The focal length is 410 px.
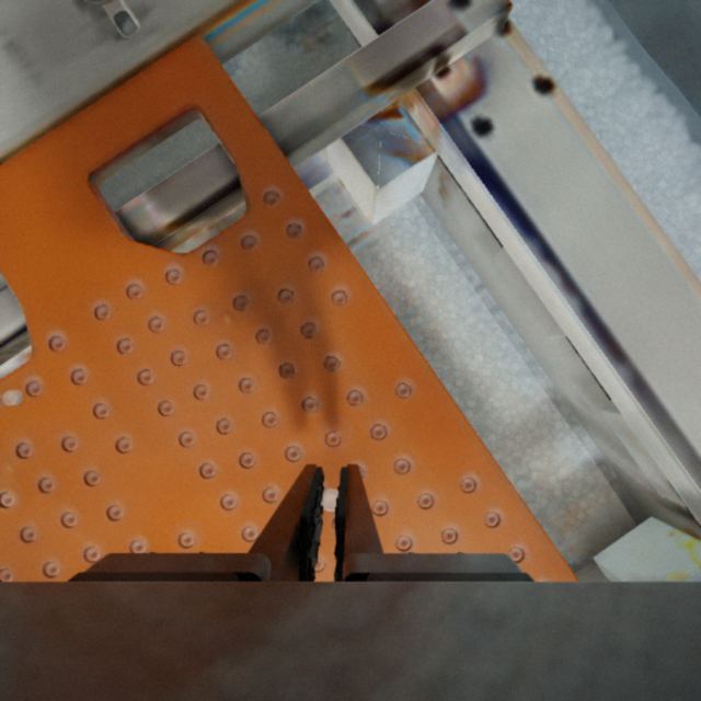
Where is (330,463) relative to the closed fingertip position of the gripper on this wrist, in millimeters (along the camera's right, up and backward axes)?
(-2, 3, -35)

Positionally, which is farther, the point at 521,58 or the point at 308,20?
the point at 308,20

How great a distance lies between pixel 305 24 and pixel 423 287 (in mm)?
239

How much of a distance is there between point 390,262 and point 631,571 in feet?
0.912

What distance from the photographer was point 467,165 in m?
0.220

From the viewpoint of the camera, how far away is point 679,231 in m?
0.334

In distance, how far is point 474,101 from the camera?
219 millimetres

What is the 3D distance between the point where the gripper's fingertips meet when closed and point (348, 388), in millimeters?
52

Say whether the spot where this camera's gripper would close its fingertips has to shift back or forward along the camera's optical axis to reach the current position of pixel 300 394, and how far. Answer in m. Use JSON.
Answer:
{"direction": "forward", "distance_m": 0.036}

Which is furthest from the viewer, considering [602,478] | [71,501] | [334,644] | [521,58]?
[602,478]

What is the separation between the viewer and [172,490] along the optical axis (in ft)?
0.612

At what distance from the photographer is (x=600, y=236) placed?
0.217m

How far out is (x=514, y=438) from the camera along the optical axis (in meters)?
0.329

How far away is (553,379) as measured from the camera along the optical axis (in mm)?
322

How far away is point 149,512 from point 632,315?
0.843 feet

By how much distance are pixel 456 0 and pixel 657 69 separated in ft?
0.780

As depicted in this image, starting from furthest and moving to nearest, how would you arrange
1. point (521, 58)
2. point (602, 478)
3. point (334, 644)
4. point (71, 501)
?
point (602, 478) > point (521, 58) > point (71, 501) > point (334, 644)

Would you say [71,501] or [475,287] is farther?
[475,287]

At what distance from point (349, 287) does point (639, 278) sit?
0.154 meters

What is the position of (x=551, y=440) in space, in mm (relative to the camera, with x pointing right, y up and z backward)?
(160, -72, -328)

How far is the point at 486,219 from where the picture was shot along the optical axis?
235mm

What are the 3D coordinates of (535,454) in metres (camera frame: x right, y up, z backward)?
(0.147, -0.083, -0.328)

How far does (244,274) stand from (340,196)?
0.582 feet

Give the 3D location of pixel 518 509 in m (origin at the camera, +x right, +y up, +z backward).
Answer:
(0.076, -0.072, -0.186)

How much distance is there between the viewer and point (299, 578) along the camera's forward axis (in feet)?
0.328

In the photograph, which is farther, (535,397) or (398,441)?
(535,397)

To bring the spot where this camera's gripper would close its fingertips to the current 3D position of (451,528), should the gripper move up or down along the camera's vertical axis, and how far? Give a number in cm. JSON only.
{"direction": "down", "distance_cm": 2.7}
